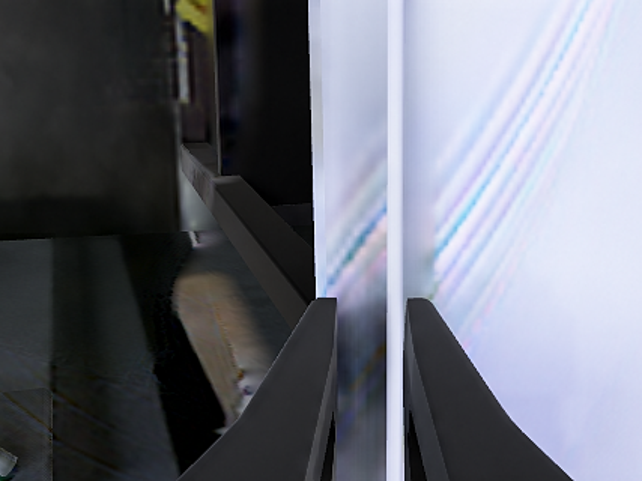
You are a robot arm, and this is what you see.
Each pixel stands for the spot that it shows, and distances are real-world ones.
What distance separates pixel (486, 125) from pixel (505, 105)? 0.5 cm
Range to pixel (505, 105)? 13.9 cm
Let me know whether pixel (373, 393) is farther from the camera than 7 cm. yes
